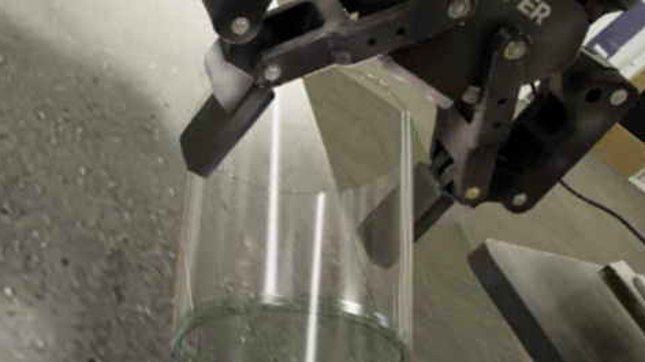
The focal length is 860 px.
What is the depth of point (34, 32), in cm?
42.0
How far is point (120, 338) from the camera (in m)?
0.31
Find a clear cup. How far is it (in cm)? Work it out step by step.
Position in the image: (319, 230)
Endpoints: (180, 232), (413, 235)
Size in the image = sqrt((413 - 180)^2 + (235 - 232)^2) = 233 px
Real size ≈ 7.4 cm
Depth = focal length * real size / size in the image = 860 * 7.4 / 233 = 27.3 cm
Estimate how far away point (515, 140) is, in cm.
31.9
